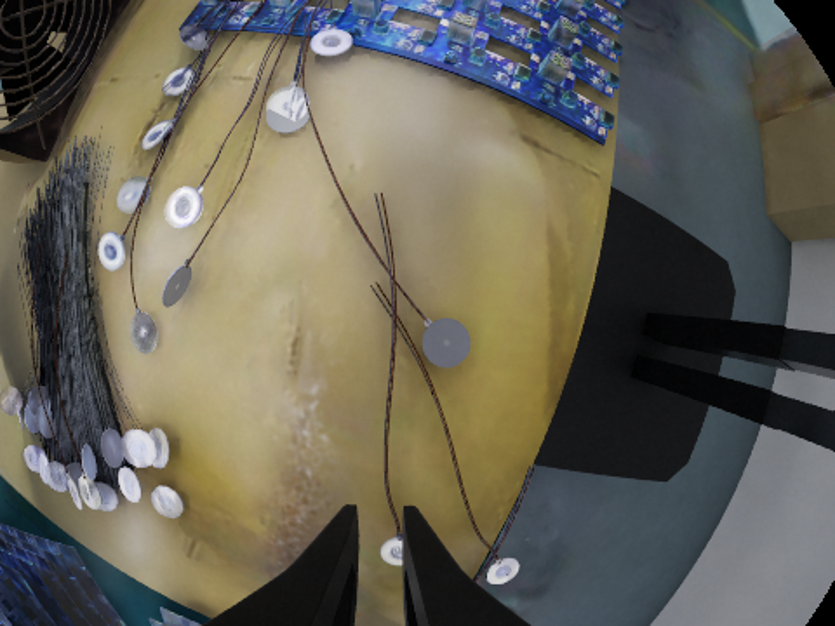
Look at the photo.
> Estimate the distance between the camera and the white disc at [392, 548]. (in cm) Use a full sentence.
Measured from the camera, the white disc at [392, 548] is 12 cm away.
> Estimate the distance between the camera and the point at [136, 491]. (in cm) Use a full sentence.
Measured from the camera, the point at [136, 491] is 11 cm away.
> Estimate the distance between the camera and the blue circuit board panel at [561, 46]. (in cm) Use a full sentence.
Measured from the camera, the blue circuit board panel at [561, 46] is 10 cm away.
